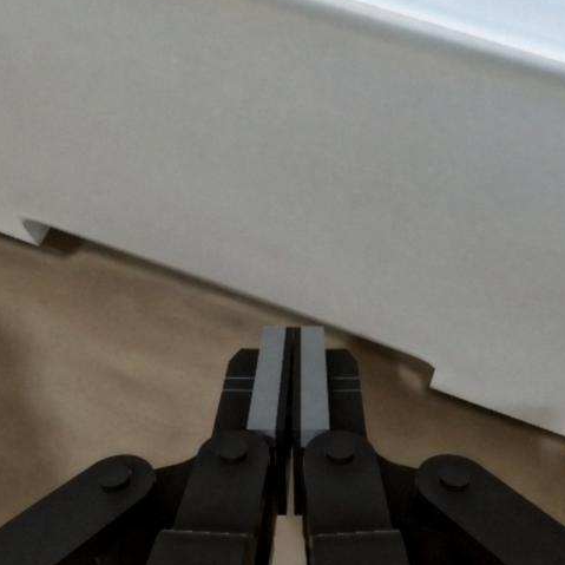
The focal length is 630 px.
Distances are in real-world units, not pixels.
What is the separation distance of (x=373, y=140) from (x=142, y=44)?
55mm

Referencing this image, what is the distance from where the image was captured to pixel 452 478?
94 mm

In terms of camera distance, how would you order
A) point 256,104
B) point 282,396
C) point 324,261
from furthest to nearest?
1. point 324,261
2. point 256,104
3. point 282,396

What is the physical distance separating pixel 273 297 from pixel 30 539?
16.0 centimetres

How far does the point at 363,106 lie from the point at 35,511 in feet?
0.315

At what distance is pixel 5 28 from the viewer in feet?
0.518

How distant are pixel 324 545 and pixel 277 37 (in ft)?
0.305

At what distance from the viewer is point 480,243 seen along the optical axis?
15.7cm

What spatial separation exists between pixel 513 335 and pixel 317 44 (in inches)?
4.53

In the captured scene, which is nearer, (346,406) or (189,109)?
(346,406)

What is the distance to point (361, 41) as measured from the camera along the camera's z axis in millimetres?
117

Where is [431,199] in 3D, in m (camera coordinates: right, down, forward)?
(0.036, -0.020, 0.150)

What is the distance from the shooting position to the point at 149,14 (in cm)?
13.4

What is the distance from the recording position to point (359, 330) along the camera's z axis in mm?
239

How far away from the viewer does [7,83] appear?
180 mm

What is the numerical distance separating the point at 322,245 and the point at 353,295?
0.030 meters

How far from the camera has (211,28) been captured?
0.130 meters

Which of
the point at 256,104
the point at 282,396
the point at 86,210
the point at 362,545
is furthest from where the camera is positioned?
the point at 86,210

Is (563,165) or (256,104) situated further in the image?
(256,104)

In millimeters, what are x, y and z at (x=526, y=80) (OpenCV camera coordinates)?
(42, -35, 110)

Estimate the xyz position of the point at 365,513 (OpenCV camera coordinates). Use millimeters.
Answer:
(12, 34, 91)

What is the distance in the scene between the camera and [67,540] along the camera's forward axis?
0.089 metres

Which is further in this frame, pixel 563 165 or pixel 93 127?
pixel 93 127
